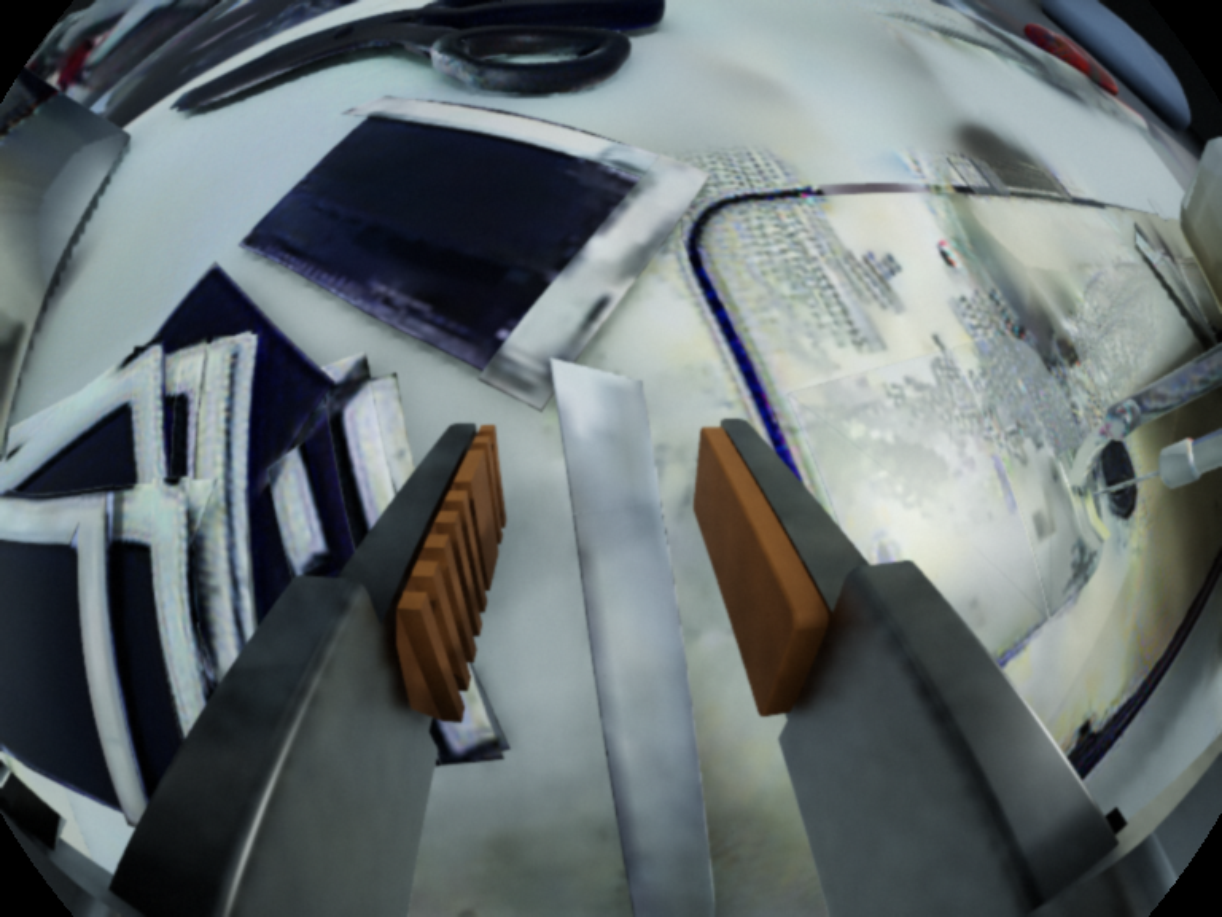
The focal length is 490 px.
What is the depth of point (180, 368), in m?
0.076
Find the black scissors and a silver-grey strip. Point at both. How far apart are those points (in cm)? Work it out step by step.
Black scissors: pixel (543, 31), depth ≈ 12.0 cm
Silver-grey strip: pixel (642, 636), depth ≈ 7.5 cm
Difference in the image plane ≈ 17.8 cm
Depth difference = 12.0 − 7.5 = 4.5 cm
Straight-line distance = √(difference in the image plane² + depth difference²) = √(17.8² + 4.5²) = 18.4 cm
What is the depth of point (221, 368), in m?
0.079
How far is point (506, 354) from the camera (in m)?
0.087
